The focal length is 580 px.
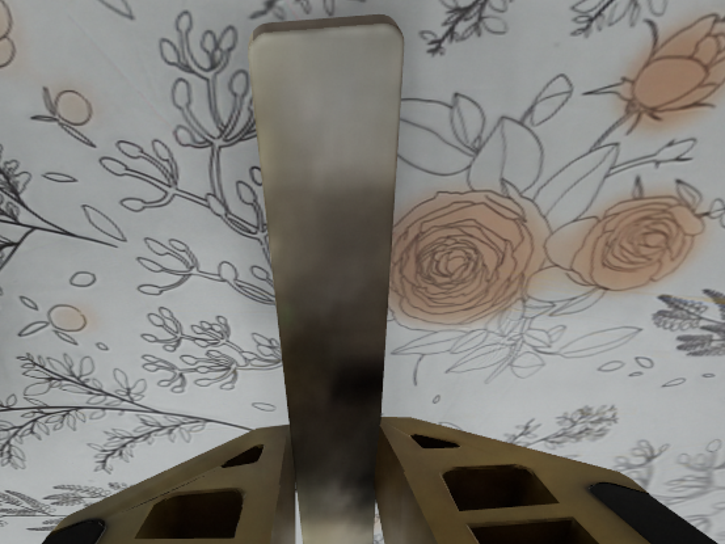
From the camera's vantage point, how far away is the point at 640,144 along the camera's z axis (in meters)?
0.13

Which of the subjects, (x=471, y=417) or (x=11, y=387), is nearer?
(x=11, y=387)

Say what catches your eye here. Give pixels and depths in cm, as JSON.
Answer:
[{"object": "beige wooden stick", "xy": [334, 412], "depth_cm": 8.3}]

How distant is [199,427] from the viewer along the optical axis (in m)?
0.17

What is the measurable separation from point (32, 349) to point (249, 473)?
0.10 meters

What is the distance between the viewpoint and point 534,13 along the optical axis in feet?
0.36

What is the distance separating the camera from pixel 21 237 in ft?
0.41

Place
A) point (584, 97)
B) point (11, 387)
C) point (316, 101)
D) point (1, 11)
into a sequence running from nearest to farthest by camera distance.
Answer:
point (316, 101) → point (1, 11) → point (584, 97) → point (11, 387)

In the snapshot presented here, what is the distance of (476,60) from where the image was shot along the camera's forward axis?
114 mm

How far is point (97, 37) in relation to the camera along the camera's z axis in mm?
103

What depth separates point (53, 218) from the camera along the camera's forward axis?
0.399 feet

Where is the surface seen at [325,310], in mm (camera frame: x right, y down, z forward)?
(-5, 5, 70)

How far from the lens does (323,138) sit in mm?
56

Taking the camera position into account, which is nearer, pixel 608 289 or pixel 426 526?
pixel 426 526

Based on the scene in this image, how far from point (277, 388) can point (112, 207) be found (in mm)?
67

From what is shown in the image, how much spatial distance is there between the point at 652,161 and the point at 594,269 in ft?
0.09

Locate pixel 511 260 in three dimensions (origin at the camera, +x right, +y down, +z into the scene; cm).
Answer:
(3.4, -0.2, 14.1)

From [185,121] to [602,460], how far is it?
0.16m
